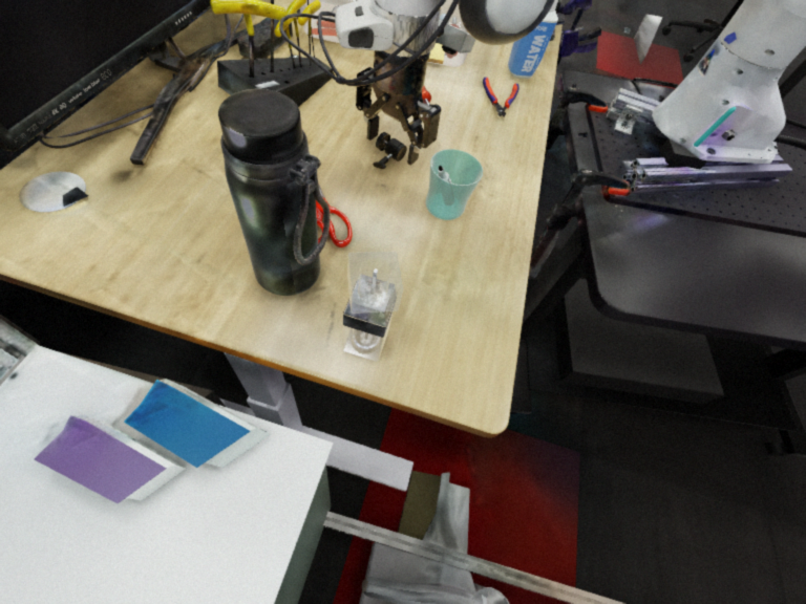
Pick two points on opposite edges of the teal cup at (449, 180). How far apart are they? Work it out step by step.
True span ≈ 10.1 cm
Opposite edges: (433, 214), (464, 152)
Span in the image = √((464 - 433)² + (214 - 152)²) = 69 px
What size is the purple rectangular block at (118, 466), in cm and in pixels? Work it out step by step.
True span ≈ 11.2 cm
Opposite edges: (58, 435), (158, 488)
Span in the image = √((158 - 58)² + (488 - 435)²) = 113 px
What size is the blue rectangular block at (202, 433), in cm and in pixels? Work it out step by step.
True span ≈ 11.8 cm
Opposite edges: (142, 401), (241, 454)
Span in the image = √((241 - 142)² + (454 - 401)²) = 112 px
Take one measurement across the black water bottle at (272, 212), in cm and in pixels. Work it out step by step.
True span ≈ 9.1 cm
Opposite edges: (238, 219), (326, 202)
Span in the image = √((326 - 238)² + (219 - 202)²) = 90 px
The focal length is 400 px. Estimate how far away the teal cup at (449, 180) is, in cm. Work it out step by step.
Depth = focal length × true span / span in the image = 400 × 10.1 / 69 = 58.6 cm
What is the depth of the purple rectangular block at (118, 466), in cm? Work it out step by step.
Depth = focal length × true span / span in the image = 400 × 11.2 / 113 = 39.6 cm
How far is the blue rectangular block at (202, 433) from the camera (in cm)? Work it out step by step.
Depth = focal length × true span / span in the image = 400 × 11.8 / 112 = 42.1 cm
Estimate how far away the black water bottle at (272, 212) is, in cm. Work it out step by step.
Depth = focal length × true span / span in the image = 400 × 9.1 / 90 = 40.4 cm
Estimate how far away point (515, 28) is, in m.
0.420
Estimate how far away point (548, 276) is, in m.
1.122
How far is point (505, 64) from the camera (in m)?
0.900
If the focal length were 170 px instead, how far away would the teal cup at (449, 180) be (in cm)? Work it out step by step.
Depth = focal length × true span / span in the image = 170 × 10.1 / 69 = 24.9 cm
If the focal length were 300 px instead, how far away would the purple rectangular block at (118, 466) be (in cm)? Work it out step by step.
Depth = focal length × true span / span in the image = 300 × 11.2 / 113 = 29.7 cm
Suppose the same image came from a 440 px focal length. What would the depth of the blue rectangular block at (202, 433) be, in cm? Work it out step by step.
Depth = focal length × true span / span in the image = 440 × 11.8 / 112 = 46.4 cm
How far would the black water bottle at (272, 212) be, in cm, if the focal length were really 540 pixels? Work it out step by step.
Depth = focal length × true span / span in the image = 540 × 9.1 / 90 = 54.6 cm
